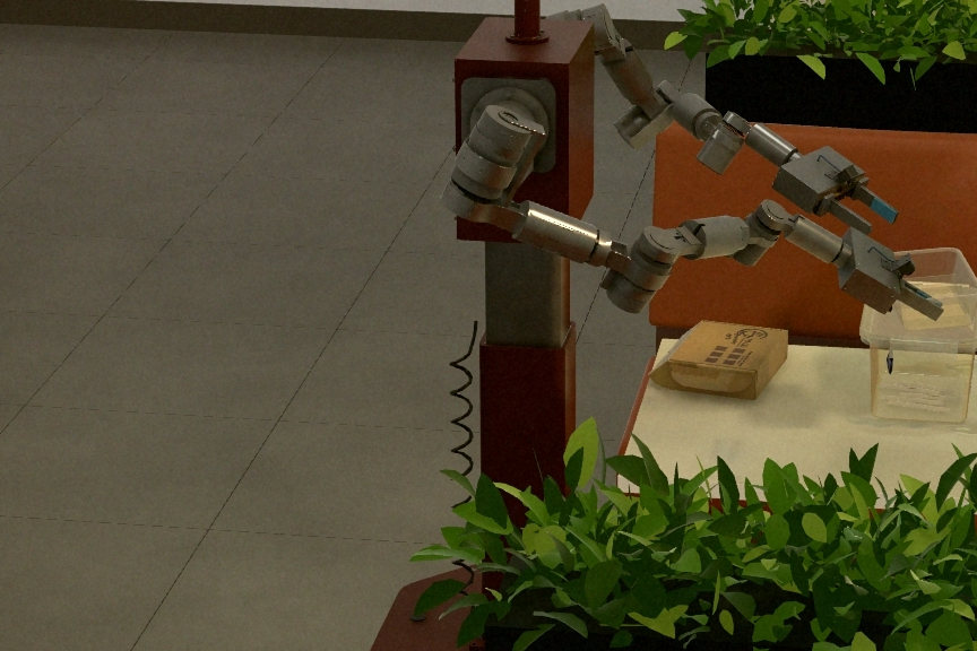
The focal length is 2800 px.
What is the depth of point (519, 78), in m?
4.160
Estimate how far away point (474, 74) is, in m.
4.204
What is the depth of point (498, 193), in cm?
400.3
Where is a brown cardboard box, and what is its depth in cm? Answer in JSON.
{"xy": [703, 353], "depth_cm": 455.9}
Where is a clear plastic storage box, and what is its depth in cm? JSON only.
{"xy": [924, 371], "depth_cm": 438.4}
